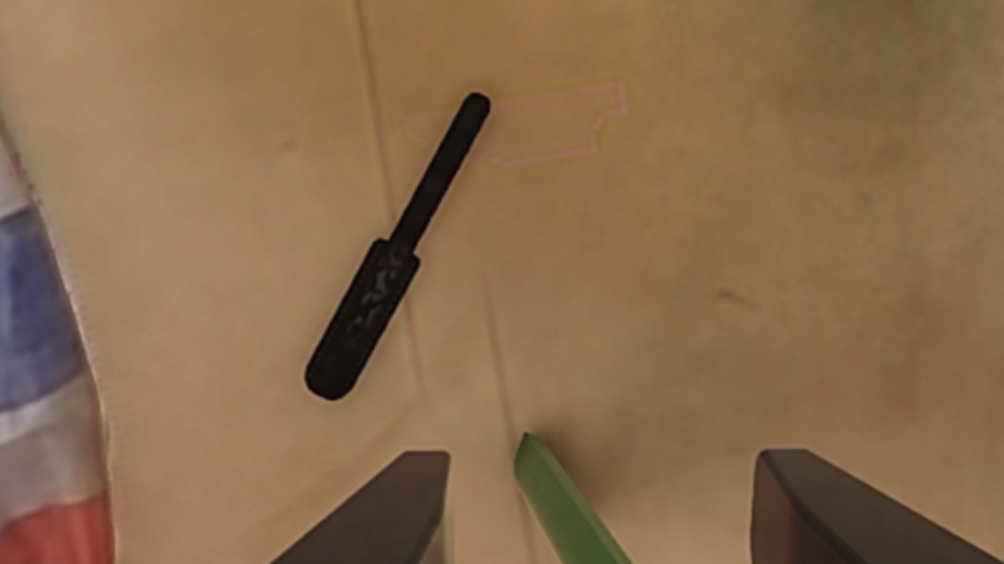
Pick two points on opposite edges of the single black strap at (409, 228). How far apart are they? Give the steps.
Real span ≈ 12.7 cm
Edge pixels: (319, 396), (482, 93)
Span in the image = √((482 − 319)² + (396 − 93)²) = 344 px
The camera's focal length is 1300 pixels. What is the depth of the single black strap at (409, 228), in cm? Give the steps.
Depth = focal length × real span / span in the image = 1300 × 12.7 / 344 = 48.0 cm
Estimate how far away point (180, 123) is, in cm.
45.2
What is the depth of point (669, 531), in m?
0.507
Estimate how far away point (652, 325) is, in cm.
48.2
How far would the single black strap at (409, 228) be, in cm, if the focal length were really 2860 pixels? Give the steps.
Depth = focal length × real span / span in the image = 2860 × 12.7 / 344 = 105.6 cm
